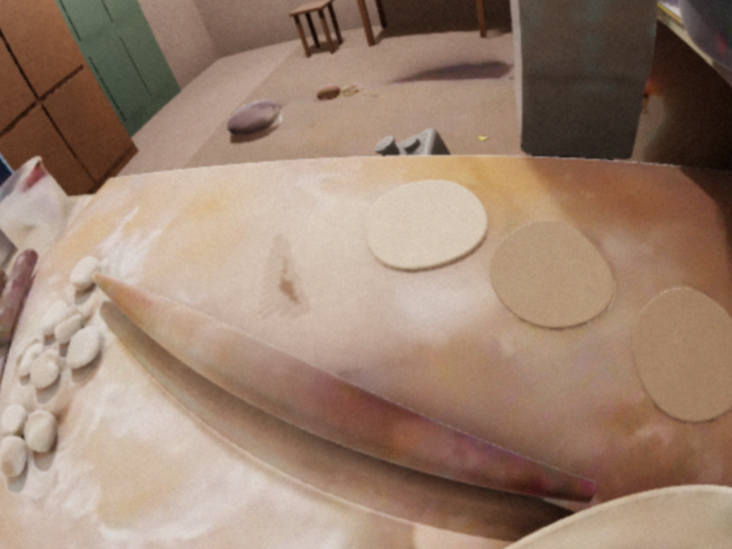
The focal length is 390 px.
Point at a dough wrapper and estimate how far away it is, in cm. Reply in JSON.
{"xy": [415, 237], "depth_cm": 22.8}
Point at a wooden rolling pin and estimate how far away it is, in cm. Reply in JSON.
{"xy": [240, 359], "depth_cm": 16.5}
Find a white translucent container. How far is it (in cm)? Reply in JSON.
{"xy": [26, 192], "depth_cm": 35.9}
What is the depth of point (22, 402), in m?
0.212
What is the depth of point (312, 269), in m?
0.233
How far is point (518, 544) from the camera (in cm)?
7.8
